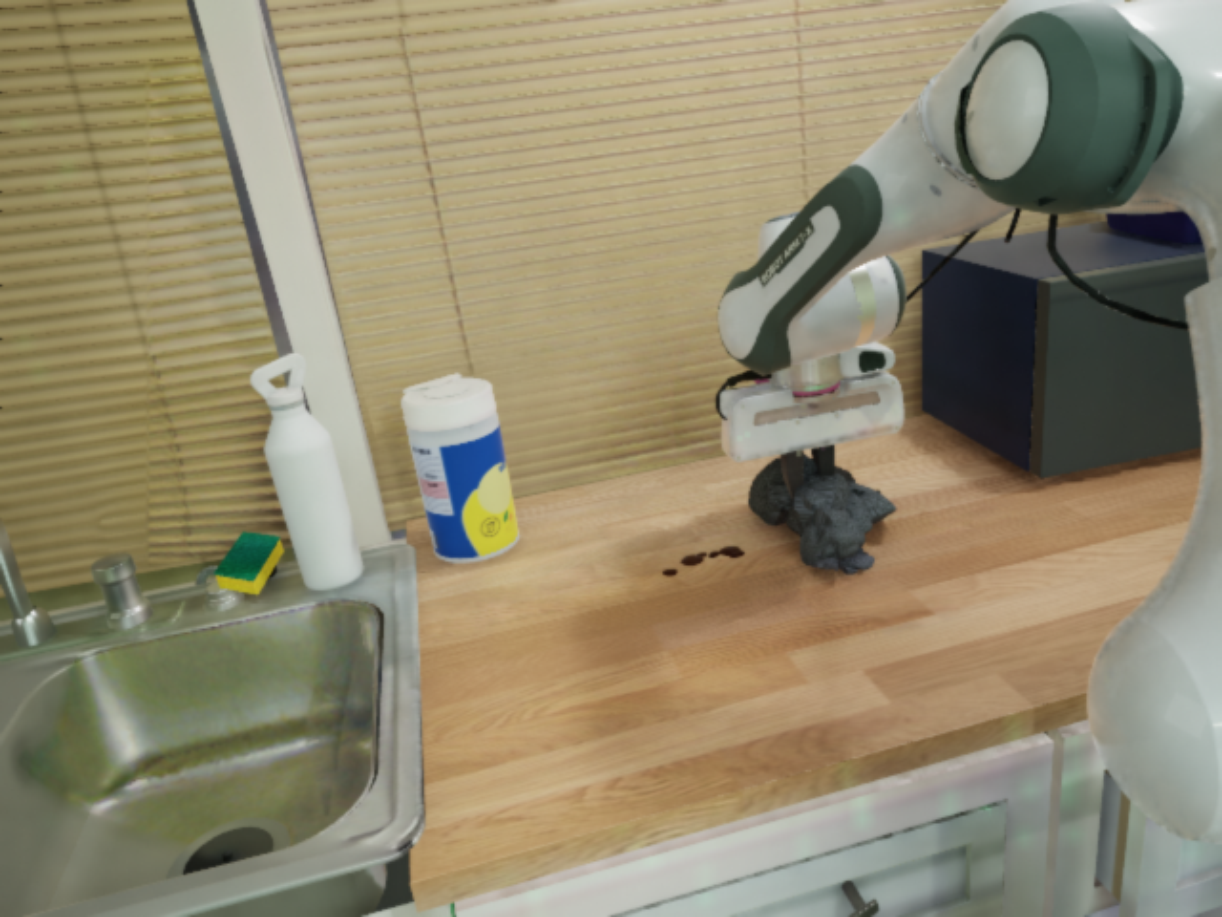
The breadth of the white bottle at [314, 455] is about 7 cm.
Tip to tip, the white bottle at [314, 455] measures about 22 cm.
